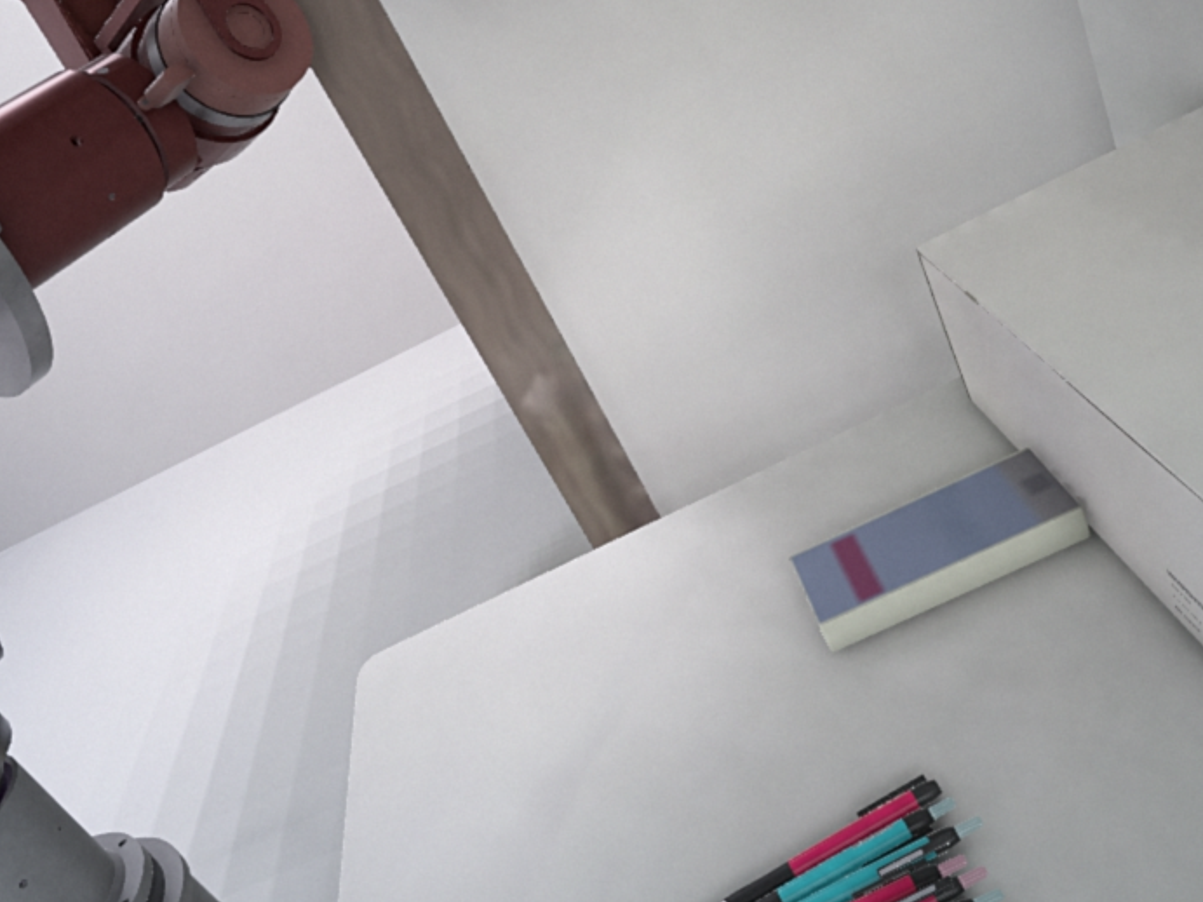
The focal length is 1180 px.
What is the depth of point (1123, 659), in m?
0.58
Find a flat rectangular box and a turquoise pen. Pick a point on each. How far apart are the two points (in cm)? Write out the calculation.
Flat rectangular box: pixel (887, 582), depth ≈ 66.0 cm
Turquoise pen: pixel (827, 869), depth ≈ 54.1 cm
Gap across the image ≈ 12.2 cm
Depth gap = 66.0 - 54.1 = 11.9 cm
Total distance = √(gap across the image² + depth gap²) = √(12.2² + 11.9²) = 17.0 cm
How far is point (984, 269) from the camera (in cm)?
68.9
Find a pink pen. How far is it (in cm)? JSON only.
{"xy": [944, 894], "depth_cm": 50.8}
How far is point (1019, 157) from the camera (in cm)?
91.5
